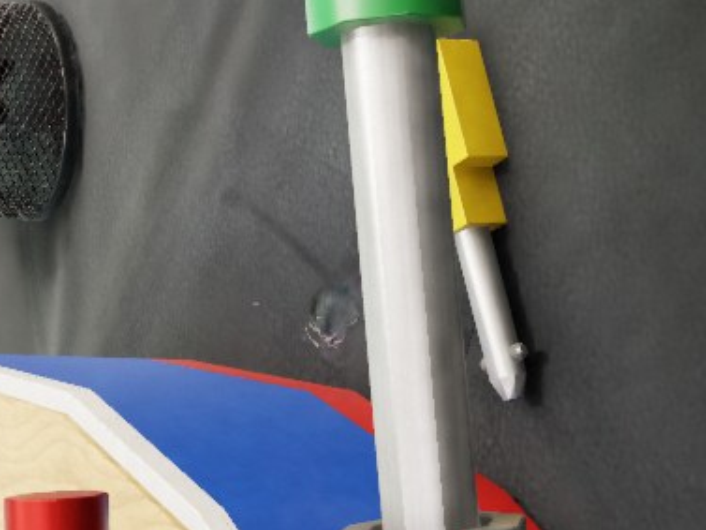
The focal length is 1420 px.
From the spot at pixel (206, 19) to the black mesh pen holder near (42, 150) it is 123 millimeters.
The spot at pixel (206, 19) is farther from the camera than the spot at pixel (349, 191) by 60 millimeters.
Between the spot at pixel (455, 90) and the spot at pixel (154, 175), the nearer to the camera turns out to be the spot at pixel (455, 90).
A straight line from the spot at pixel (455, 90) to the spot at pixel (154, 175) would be 174 millimeters long.
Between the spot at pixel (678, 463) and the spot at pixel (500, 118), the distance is 88 millimeters.
